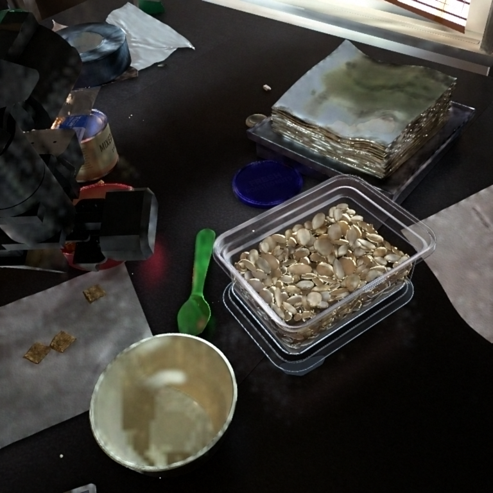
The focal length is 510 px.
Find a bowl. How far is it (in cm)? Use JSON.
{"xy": [151, 394], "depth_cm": 44.9}
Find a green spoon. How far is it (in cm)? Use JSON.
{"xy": [199, 315], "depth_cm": 52.0}
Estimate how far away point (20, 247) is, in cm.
41.9
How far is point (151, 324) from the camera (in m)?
0.52
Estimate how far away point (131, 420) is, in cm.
43.3
